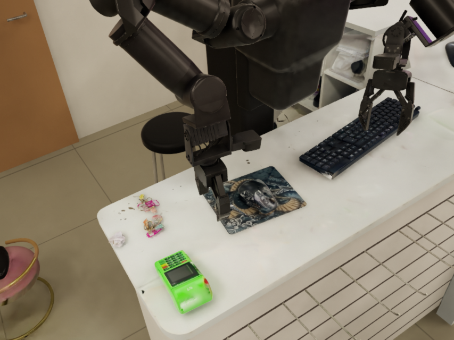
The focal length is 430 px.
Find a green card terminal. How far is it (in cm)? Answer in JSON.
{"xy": [188, 297], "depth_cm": 88.9}
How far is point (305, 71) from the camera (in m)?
1.160
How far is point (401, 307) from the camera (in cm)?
161.6
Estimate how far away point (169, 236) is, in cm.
109.2
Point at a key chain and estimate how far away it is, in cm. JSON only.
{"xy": [157, 227], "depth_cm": 110.1}
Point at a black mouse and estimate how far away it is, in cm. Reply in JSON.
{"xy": [262, 198], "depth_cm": 111.4}
